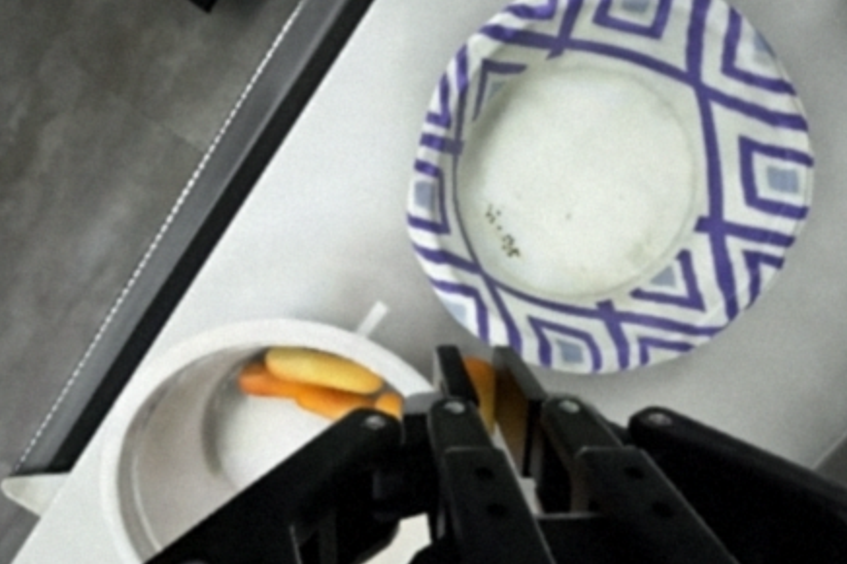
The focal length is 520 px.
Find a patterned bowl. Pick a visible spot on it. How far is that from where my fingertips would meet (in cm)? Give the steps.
Where the fingertips would meet: pixel (472, 376), depth ≈ 16.5 cm
Patterned bowl: pixel (566, 191), depth ≈ 23.4 cm
Forward = object depth − fingertip depth = 23.4 − 16.5 = 6.9 cm
Right of the fingertips ≈ 5.2 cm
Down from the fingertips ≈ -6.5 cm
Distance = √(forward² + right² + down²) = √(6.9² + 5.2² + (-6.5)²) = 10.8 cm
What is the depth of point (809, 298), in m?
0.238
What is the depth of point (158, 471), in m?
0.230
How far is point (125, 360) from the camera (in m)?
0.315
